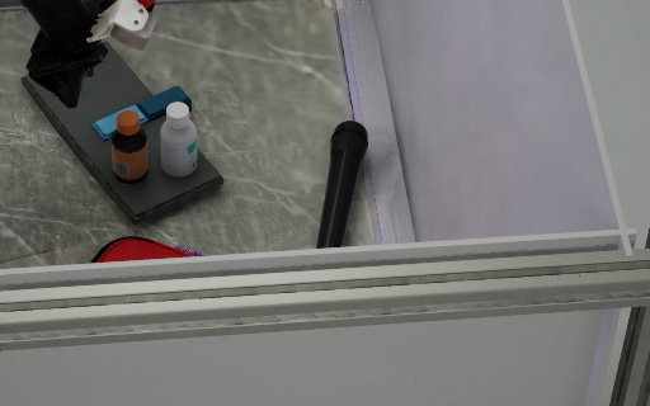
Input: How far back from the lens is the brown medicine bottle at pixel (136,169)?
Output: Roughly 8.6 feet
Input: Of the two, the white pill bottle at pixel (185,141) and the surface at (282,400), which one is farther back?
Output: The white pill bottle at pixel (185,141)
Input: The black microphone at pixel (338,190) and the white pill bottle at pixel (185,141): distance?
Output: Roughly 0.6 feet
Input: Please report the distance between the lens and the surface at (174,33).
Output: Roughly 9.4 feet
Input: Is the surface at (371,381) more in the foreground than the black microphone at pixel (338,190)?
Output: Yes
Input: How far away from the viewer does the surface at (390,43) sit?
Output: Roughly 9.1 feet
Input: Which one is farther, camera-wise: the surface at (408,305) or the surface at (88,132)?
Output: The surface at (88,132)
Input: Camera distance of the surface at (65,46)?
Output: Roughly 8.0 feet
